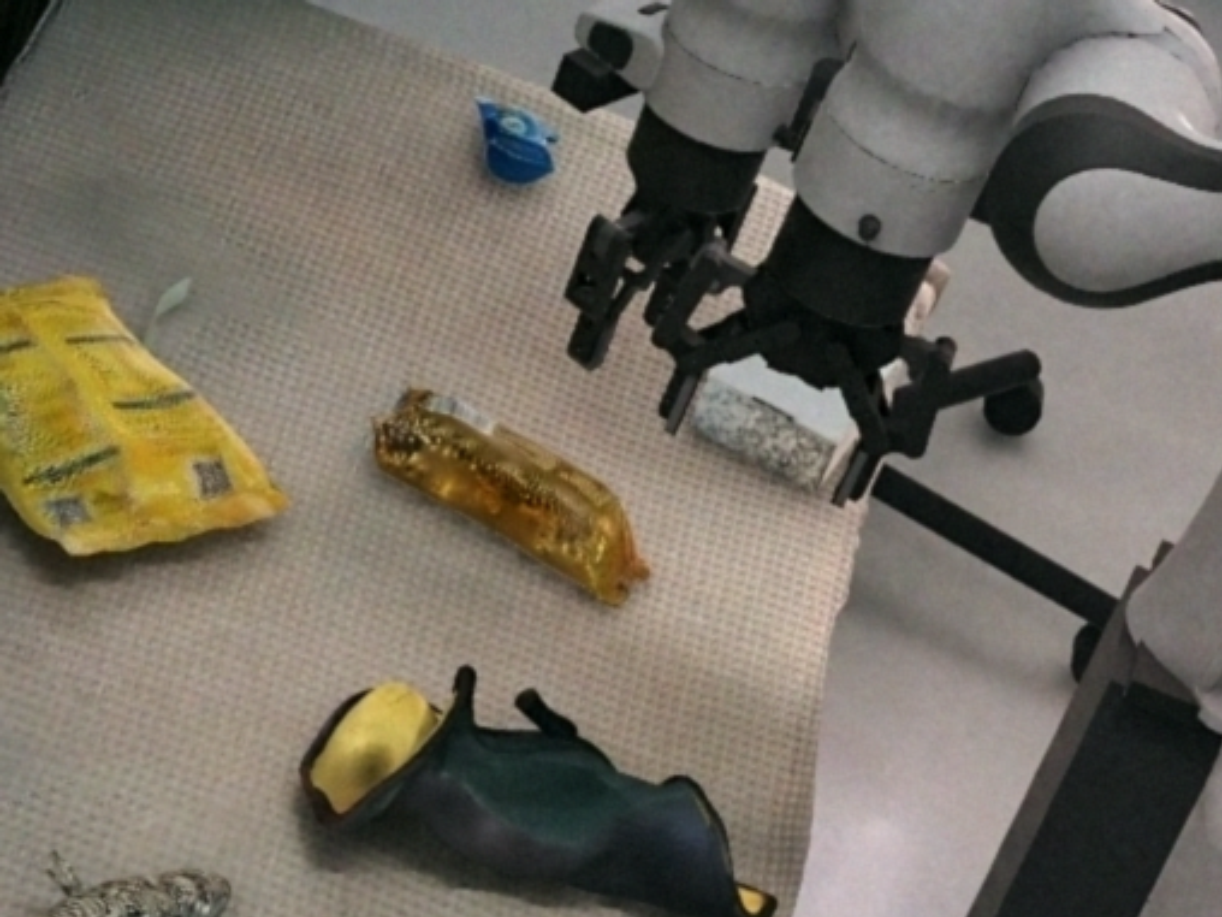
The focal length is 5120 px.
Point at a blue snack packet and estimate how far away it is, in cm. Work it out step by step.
Location: (506, 155)
Edge pixels: (499, 180), (521, 108)
Apparent size = √((521 - 499)² + (180 - 108)²) = 75 px
True size ≈ 4.9 cm
Distance = focal length × true size / apparent size = 5120 × 4.9 / 75 = 334.5 cm
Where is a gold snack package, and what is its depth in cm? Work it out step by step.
Location: (446, 436)
Edge pixels: (390, 415), (651, 569)
Apparent size = √((651 - 390)² + (569 - 415)²) = 303 px
True size ≈ 17.9 cm
Distance = focal length × true size / apparent size = 5120 × 17.9 / 303 = 302.5 cm
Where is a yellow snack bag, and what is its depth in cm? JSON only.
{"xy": [128, 444], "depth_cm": 286.0}
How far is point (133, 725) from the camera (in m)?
2.75
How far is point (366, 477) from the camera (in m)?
3.01
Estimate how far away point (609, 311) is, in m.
2.92
